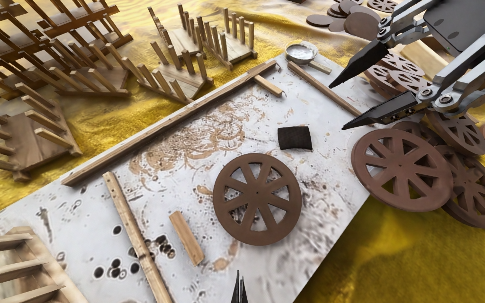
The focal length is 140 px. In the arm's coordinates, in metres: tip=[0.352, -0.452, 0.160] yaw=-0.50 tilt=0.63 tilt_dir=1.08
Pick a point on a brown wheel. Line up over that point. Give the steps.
Brown wheel: pixel (441, 188)
Going straight down, the gripper lands at: (241, 251)
Gap right in the picture ≈ 0.290 m
Gap up in the picture ≈ 0.078 m
Picture right, in the arm's axes = (cos(yaw), sin(yaw)) = (cos(-0.50), sin(-0.50)) = (0.878, -0.479)
Picture up, in the arm's axes = (-sin(yaw), cos(yaw)) = (0.479, 0.878)
Move = gap right * picture right + gap up * picture up = 0.290 * (0.878, -0.479) + 0.078 * (0.479, 0.878) = (0.292, -0.070) m
New position = tip + move = (0.352, -0.452) + (0.292, -0.070) = (0.644, -0.522) m
Distance to move = sqrt(0.292^2 + (-0.070)^2) = 0.300 m
Lined up before moving (within 0.02 m)? 0.300 >= 0.02, so no
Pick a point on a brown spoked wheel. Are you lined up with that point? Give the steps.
Brown spoked wheel: pixel (228, 224)
Going straight down, the gripper lands at: (241, 251)
Gap right in the picture ≈ -0.017 m
Gap up in the picture ≈ 0.032 m
Picture right, in the arm's axes = (cos(yaw), sin(yaw)) = (cos(-0.50), sin(-0.50)) = (0.878, -0.479)
Picture up, in the arm's axes = (-sin(yaw), cos(yaw)) = (0.479, 0.878)
Move = gap right * picture right + gap up * picture up = -0.017 * (0.878, -0.479) + 0.032 * (0.479, 0.878) = (0.000, 0.036) m
New position = tip + move = (0.352, -0.452) + (0.000, 0.036) = (0.352, -0.416) m
Distance to move = sqrt(0.000^2 + 0.036^2) = 0.036 m
Lined up (within 0.02 m)? 0.036 >= 0.02, so no
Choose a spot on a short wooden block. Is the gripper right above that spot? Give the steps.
Short wooden block: pixel (188, 239)
Going straight down, the gripper lands at: (241, 251)
Gap right in the picture ≈ -0.065 m
Gap up in the picture ≈ 0.016 m
Picture right, in the arm's axes = (cos(yaw), sin(yaw)) = (cos(-0.50), sin(-0.50)) = (0.878, -0.479)
Picture up, in the arm's axes = (-sin(yaw), cos(yaw)) = (0.479, 0.878)
Move = gap right * picture right + gap up * picture up = -0.065 * (0.878, -0.479) + 0.016 * (0.479, 0.878) = (-0.049, 0.045) m
New position = tip + move = (0.352, -0.452) + (-0.049, 0.045) = (0.303, -0.407) m
Distance to move = sqrt((-0.049)^2 + 0.045^2) = 0.067 m
Lined up (within 0.02 m)? 0.067 >= 0.02, so no
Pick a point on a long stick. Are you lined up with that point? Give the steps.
Long stick: pixel (125, 146)
Going straight down, the gripper lands at: (241, 251)
Gap right in the picture ≈ -0.188 m
Gap up in the picture ≈ 0.144 m
Picture right, in the arm's axes = (cos(yaw), sin(yaw)) = (cos(-0.50), sin(-0.50)) = (0.878, -0.479)
Picture up, in the arm's axes = (-sin(yaw), cos(yaw)) = (0.479, 0.878)
Move = gap right * picture right + gap up * picture up = -0.188 * (0.878, -0.479) + 0.144 * (0.479, 0.878) = (-0.096, 0.216) m
New position = tip + move = (0.352, -0.452) + (-0.096, 0.216) = (0.256, -0.236) m
Distance to move = sqrt((-0.096)^2 + 0.216^2) = 0.236 m
Lined up (within 0.02 m)? 0.236 >= 0.02, so no
